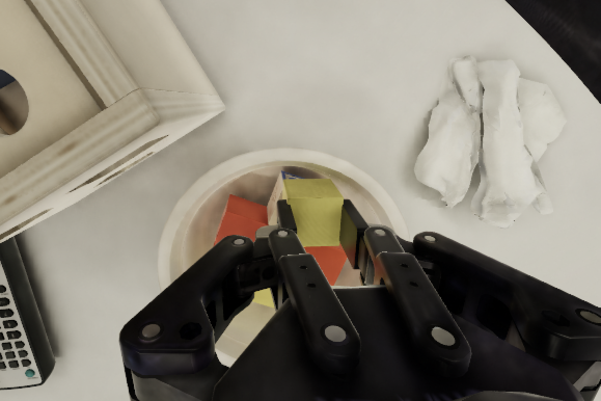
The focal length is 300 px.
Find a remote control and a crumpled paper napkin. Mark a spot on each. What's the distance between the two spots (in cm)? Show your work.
Remote control: pixel (11, 346), depth: about 23.7 cm
Crumpled paper napkin: pixel (534, 110), depth: about 21.5 cm
Difference across the image: about 43.1 cm
Depth difference = 23.7 - 21.5 = 2.2 cm
Straight-line distance = sqrt(difference across the image^2 + depth difference^2) = sqrt(43.1^2 + 2.2^2) = 43.2 cm
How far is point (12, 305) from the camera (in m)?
0.229
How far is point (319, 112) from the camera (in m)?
0.221
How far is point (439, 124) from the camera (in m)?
0.211
